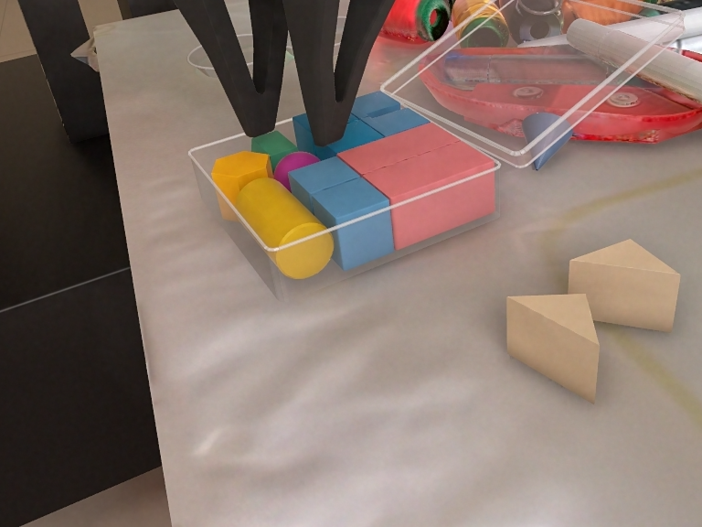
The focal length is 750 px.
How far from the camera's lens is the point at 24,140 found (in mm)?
796

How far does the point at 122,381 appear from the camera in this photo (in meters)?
0.622

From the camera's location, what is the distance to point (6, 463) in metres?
0.613

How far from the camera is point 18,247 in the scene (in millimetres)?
617

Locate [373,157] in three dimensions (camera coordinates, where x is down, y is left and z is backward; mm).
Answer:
(-37, -8, -261)

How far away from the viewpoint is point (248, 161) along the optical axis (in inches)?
10.69

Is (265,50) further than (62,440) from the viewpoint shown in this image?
No

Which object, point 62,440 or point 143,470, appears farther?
point 143,470

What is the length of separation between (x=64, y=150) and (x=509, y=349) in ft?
2.180

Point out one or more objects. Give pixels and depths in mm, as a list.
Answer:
- pink blocks (429, 143): 265 mm
- beige wedge block (642, 285): 198 mm

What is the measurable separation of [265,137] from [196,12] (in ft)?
0.202

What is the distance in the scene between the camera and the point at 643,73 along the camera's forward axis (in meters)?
0.297

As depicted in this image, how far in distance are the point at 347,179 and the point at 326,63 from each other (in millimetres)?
38

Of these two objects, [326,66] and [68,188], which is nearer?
[326,66]

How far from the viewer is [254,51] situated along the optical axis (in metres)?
0.275

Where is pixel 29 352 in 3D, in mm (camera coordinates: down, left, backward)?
(67, 241, -574)

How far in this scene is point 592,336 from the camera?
6.96 inches
